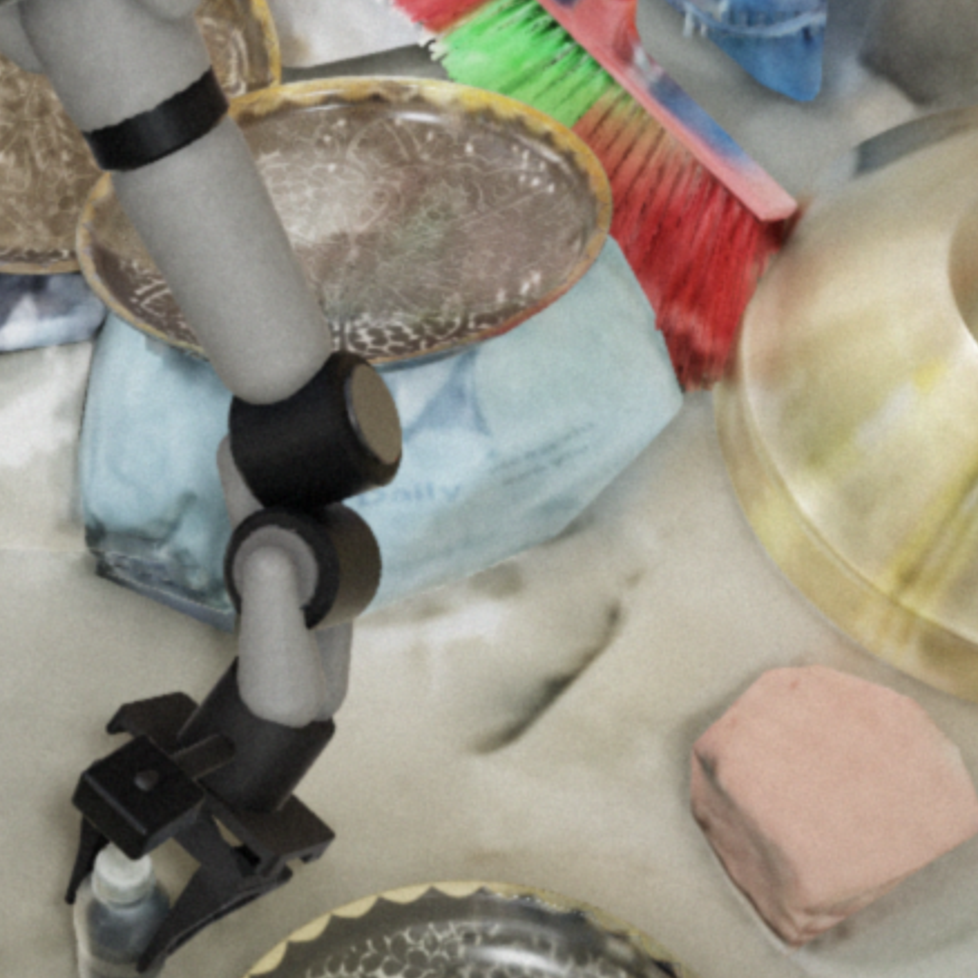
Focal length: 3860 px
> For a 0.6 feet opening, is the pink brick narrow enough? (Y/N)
Y
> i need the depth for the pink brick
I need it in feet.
6.1 feet
